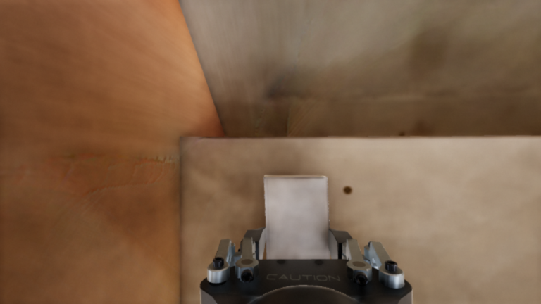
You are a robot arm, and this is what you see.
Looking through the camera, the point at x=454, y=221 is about 226 mm away.
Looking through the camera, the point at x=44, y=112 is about 135 mm away.
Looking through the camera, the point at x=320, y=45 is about 283 mm away.
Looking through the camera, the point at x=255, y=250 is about 164 mm away.
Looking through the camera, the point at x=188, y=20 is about 280 mm away.
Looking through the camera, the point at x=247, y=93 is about 344 mm away.
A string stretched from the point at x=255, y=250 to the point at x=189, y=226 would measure 135 mm.
